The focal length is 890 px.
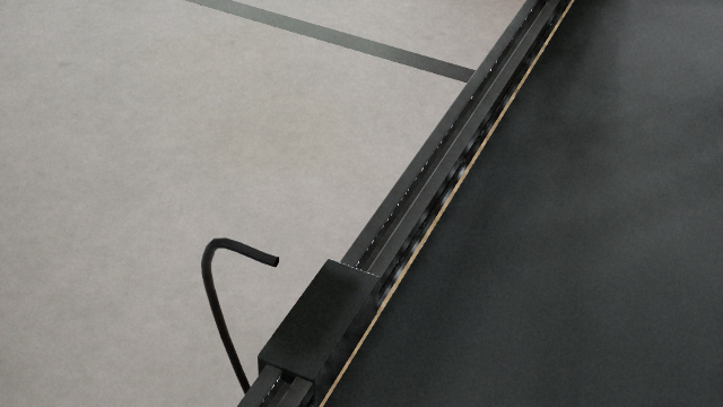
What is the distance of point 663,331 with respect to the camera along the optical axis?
373mm

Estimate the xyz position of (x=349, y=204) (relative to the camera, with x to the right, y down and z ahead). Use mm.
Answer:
(-23, 1, 1703)

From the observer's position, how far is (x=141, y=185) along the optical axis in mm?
1713

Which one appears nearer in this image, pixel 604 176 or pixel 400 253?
pixel 400 253

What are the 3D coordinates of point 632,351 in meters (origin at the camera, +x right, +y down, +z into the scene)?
(0.111, 0.060, 0.365)

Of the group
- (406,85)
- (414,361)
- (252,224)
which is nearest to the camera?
(414,361)

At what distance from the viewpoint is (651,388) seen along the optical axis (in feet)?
1.150

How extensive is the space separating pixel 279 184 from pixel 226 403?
20.53 inches

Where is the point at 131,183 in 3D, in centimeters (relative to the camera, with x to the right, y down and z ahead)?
(-44.3, -3.8, 171.7)

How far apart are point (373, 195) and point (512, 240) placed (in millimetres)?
1316

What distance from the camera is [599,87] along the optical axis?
51.6 centimetres

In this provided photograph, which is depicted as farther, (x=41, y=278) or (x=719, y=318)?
(x=41, y=278)

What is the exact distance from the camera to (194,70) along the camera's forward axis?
6.663ft

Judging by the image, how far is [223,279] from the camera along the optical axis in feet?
5.033

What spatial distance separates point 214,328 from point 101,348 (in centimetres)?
17.8

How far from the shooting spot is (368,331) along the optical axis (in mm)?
373

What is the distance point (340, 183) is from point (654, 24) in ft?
3.925

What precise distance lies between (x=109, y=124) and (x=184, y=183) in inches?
10.20

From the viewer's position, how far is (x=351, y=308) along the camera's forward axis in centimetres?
35.2

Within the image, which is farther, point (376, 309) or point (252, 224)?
point (252, 224)

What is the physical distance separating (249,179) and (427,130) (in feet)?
1.334

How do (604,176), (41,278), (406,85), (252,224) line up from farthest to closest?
(406,85) → (252,224) → (41,278) → (604,176)

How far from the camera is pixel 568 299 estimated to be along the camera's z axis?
0.385 meters
